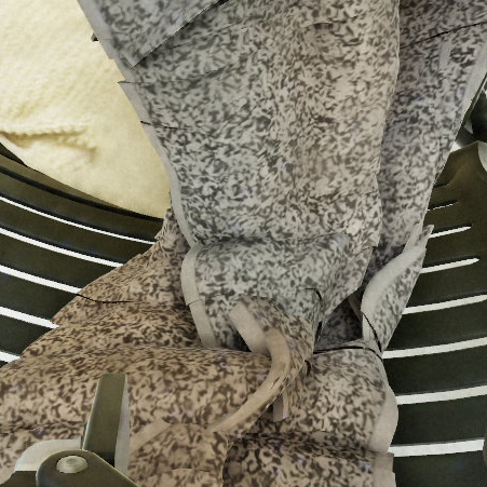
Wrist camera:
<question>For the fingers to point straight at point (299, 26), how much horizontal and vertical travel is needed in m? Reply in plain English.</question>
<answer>The move is 0.021 meters to the right and 0.101 meters up.</answer>
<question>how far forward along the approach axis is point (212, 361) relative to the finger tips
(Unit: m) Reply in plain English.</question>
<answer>Around 0.085 meters to go.</answer>
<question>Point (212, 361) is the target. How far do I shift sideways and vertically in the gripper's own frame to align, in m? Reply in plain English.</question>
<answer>To line the gripper up with point (212, 361) in its own frame, it should move 0.017 meters to the left and 0.030 meters down.</answer>
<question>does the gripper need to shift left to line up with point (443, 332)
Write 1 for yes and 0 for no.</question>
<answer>0</answer>
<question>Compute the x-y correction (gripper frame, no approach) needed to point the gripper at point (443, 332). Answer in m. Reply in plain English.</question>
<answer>The alignment correction needed for point (443, 332) in the gripper's frame is 0.102 meters to the right and 0.041 meters down.</answer>
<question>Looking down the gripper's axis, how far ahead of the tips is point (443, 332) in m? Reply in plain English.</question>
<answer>0.148 meters along the approach axis.</answer>
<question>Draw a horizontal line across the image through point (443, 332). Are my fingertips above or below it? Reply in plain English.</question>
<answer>The fingertips appear below point (443, 332) in the image.</answer>
